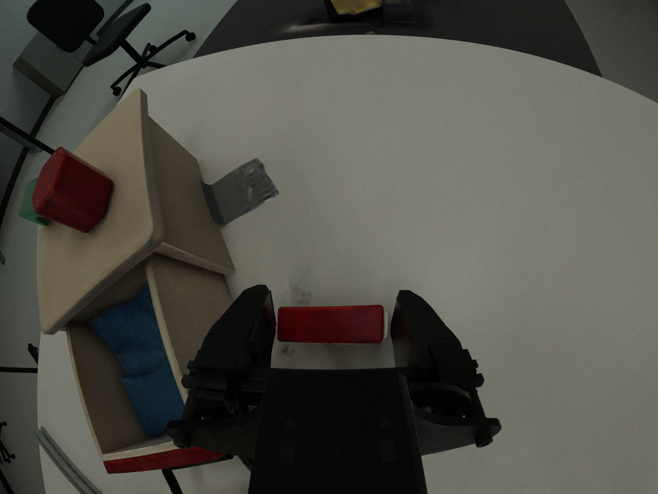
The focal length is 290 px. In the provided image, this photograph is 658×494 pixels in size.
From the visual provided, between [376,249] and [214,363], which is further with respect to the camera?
[376,249]

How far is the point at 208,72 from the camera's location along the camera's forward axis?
1.034ft

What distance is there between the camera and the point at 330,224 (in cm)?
22.2

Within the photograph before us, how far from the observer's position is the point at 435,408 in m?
0.075

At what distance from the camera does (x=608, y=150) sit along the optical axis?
18.0 centimetres

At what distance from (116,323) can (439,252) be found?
0.244 m

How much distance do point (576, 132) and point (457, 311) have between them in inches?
8.25

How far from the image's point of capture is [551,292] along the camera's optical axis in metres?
0.170

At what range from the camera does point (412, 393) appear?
6.7cm

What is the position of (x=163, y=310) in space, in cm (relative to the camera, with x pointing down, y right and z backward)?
(3.4, -8.8, -13.7)

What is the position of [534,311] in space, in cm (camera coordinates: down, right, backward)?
(4.6, 14.7, -17.1)

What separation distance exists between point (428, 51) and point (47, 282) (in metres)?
0.404

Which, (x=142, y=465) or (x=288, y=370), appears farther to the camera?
(x=142, y=465)

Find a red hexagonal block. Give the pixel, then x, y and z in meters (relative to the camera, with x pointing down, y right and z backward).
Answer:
(73, 201), at (-0.025, -0.141, -0.118)

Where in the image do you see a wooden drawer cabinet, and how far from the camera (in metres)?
(163,182), 0.178 metres

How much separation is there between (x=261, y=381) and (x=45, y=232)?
23.6cm

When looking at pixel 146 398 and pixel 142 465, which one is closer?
pixel 142 465

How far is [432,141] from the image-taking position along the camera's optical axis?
0.221 metres

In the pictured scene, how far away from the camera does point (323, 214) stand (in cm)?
22.5
